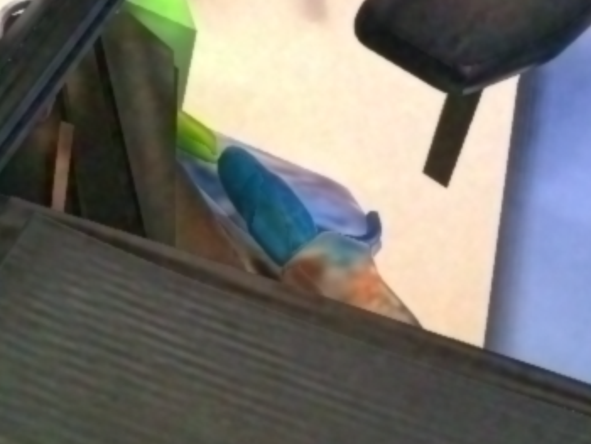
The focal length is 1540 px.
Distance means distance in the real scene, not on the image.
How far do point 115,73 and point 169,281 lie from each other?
1.277ft

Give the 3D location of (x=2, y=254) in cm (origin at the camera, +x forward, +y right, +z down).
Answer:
(45.7, -8.7, 1.0)

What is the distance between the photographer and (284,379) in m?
0.440

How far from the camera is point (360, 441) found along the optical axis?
42.7 centimetres

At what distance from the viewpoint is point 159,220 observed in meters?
0.748

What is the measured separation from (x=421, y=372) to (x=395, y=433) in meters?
0.027

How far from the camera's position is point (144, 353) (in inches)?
17.17

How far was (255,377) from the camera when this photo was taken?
17.24 inches

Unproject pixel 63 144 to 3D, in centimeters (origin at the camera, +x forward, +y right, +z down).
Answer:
(76.8, -11.5, -3.9)

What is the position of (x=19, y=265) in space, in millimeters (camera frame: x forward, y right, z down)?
(453, -81, 13)

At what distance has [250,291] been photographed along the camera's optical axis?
1.531 ft

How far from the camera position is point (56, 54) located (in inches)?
19.94

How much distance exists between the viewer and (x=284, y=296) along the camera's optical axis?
18.43 inches

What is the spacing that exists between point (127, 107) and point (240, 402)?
15.97 inches

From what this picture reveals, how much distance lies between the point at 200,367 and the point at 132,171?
0.347 metres

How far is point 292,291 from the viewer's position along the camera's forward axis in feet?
1.544
